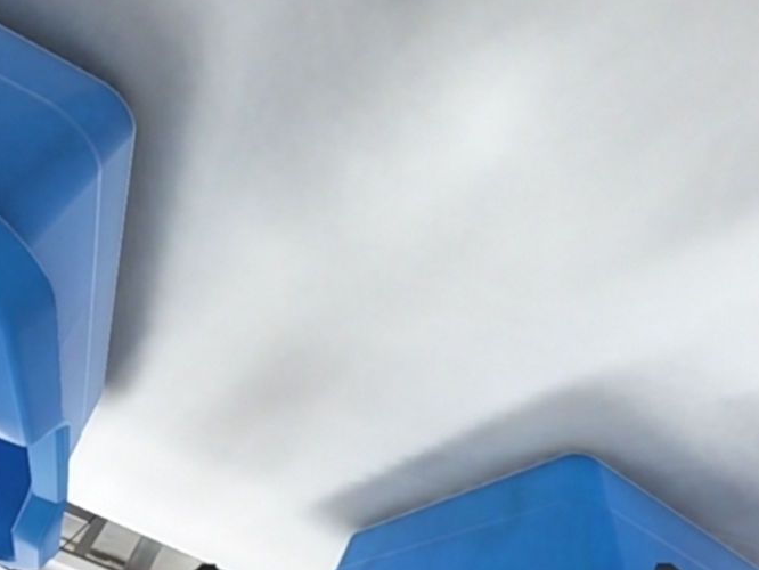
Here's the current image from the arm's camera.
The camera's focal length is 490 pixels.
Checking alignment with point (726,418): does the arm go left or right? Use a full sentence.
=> To reach point (726,418), the hand has to go right.
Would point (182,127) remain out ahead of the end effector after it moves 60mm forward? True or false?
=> True.
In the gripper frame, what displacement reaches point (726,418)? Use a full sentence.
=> The TCP reaches point (726,418) after a tool-frame translation of 113mm to the right, 26mm down and 73mm forward.
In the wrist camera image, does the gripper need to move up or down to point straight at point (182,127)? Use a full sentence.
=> To point straight at point (182,127), the robot's hand shifts in its camera picture up.
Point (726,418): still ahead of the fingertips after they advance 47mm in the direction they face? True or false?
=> True.
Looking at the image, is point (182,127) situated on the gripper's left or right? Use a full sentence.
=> In the photo, point (182,127) is found to the left of the gripper.
